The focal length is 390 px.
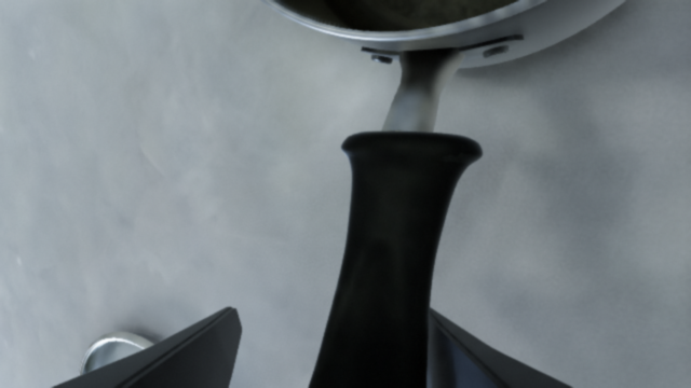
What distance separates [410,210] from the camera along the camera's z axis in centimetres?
9.4

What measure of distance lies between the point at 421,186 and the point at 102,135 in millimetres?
283

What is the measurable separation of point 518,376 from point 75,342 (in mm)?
419

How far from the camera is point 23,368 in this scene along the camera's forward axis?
0.42 meters

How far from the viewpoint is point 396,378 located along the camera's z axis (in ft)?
0.28

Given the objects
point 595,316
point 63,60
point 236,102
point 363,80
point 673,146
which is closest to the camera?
point 673,146

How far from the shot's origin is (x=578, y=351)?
0.542 feet

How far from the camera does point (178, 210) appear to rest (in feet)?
0.87

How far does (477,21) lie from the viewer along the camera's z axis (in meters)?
0.09

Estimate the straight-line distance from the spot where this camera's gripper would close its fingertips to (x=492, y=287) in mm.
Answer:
95

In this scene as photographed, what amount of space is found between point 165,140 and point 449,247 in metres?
0.20

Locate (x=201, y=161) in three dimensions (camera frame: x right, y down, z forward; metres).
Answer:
(-0.092, -0.021, 0.249)

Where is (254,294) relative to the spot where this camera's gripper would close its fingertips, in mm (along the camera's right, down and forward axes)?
(-52, 27, 131)

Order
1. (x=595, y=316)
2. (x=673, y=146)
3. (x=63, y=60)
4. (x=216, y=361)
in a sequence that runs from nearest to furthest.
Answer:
(x=216, y=361) → (x=673, y=146) → (x=595, y=316) → (x=63, y=60)

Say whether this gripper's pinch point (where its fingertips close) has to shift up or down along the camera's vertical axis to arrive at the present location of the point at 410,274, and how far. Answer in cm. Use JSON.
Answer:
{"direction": "up", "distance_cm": 1.8}

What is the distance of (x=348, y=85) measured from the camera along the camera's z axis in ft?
0.64

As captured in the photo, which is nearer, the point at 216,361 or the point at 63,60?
the point at 216,361

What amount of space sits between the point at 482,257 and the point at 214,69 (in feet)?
0.60

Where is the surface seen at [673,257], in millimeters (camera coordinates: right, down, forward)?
(122, 23, 145)

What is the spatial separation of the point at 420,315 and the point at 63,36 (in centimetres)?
34.0

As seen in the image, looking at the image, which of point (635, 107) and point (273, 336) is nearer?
point (635, 107)

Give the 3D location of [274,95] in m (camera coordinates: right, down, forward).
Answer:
(-0.039, -0.054, 0.215)

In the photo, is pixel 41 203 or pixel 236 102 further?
pixel 41 203

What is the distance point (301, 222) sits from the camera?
22.0 centimetres

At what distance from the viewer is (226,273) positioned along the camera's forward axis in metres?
0.25

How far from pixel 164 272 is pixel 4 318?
28.2 centimetres

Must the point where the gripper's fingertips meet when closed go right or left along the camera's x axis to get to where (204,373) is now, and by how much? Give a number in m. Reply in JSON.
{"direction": "left", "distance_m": 0.027}
